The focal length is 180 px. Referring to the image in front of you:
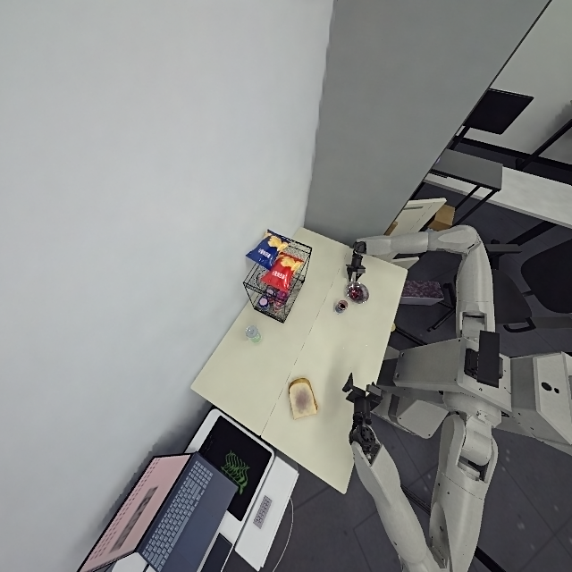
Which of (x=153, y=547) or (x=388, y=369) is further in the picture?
(x=388, y=369)

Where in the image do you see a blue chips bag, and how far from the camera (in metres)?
(266, 246), 0.814 metres

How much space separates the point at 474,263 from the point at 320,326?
74.2 cm

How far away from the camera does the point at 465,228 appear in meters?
0.80

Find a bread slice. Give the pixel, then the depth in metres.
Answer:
(300, 401), 0.843 metres

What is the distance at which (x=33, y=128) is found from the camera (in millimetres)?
216

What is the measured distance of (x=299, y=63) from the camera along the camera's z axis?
1.874 ft

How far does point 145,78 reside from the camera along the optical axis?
0.921ft

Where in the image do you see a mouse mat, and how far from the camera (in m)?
(243,460), 0.909 m

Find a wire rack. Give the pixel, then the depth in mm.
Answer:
(273,316), 1057 mm

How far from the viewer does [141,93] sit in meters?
0.28

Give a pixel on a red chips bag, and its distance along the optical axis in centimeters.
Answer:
[283, 278], 77.8 centimeters

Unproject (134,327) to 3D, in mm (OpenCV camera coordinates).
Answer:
(-390, 107, 468)

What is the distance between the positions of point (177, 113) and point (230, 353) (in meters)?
0.93

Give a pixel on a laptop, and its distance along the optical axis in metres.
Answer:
(179, 532), 0.789 metres

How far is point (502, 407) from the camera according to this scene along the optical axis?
0.60 metres

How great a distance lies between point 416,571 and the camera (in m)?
0.52

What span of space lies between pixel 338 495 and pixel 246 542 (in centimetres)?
81.3

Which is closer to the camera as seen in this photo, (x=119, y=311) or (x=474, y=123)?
(x=119, y=311)

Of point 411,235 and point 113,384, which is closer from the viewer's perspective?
point 113,384

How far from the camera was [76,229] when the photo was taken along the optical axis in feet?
0.95

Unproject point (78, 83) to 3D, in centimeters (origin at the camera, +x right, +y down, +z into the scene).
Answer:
(-26.2, -25.5, 23.0)

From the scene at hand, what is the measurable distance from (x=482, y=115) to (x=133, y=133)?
7.408 ft
